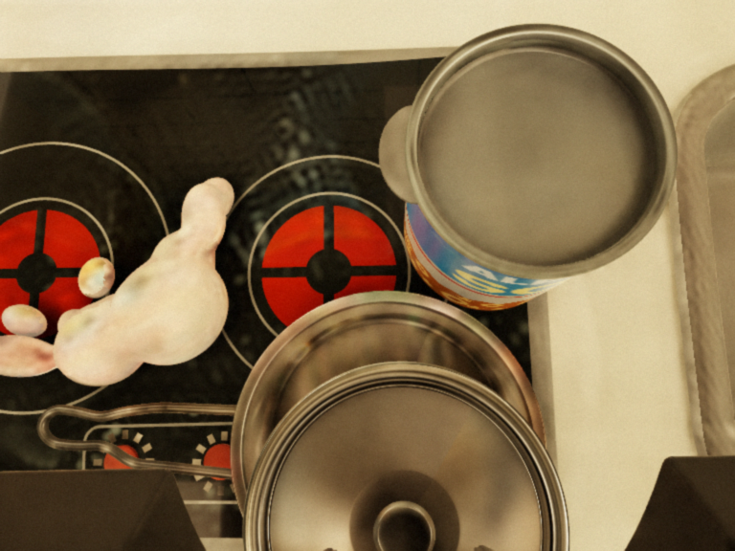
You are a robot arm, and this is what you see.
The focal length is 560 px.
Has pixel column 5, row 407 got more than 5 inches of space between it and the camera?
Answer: Yes.
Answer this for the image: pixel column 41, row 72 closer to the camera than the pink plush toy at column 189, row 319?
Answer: No.
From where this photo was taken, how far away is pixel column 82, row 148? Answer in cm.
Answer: ~22.6 centimeters.
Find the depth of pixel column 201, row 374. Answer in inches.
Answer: ~8.2 inches.
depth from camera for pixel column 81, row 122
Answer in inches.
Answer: ~9.0 inches.
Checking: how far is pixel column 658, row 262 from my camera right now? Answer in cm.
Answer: ~21.1 centimeters.
